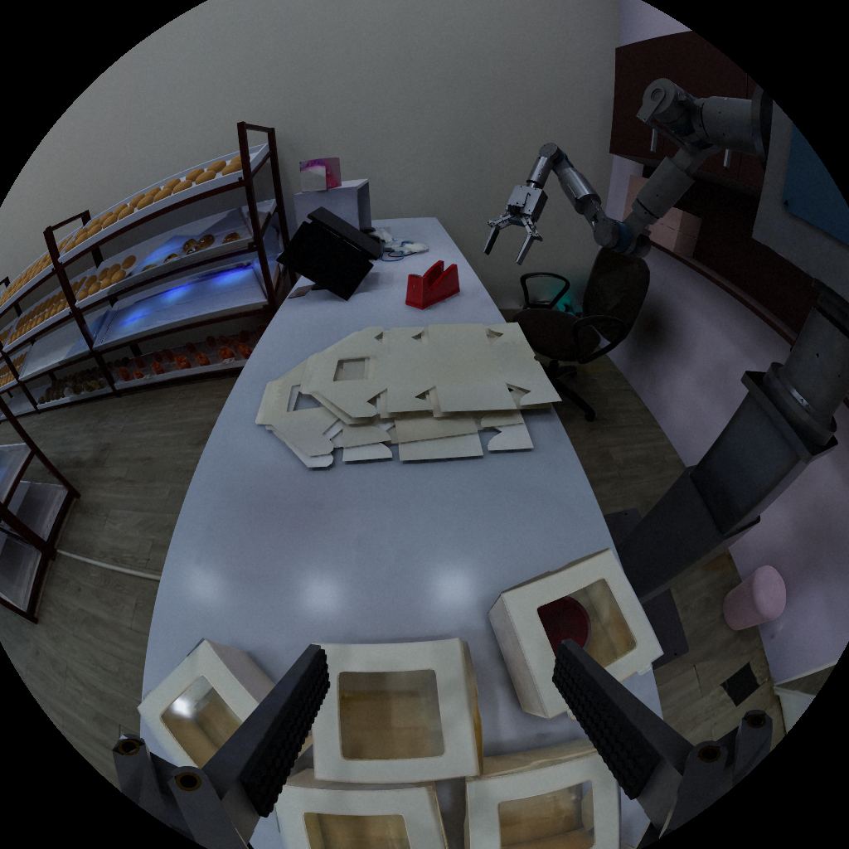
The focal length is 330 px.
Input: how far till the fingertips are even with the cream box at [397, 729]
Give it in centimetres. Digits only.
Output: 7.7
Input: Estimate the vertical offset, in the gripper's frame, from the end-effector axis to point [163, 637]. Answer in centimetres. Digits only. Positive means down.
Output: 15.6
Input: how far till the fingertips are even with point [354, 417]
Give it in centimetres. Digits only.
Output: 36.7
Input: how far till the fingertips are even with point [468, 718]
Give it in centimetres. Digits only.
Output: 8.2
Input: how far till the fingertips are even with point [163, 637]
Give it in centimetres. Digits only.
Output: 17.1
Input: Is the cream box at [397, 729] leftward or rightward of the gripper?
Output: left
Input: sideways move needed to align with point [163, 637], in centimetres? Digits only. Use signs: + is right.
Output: -34.9
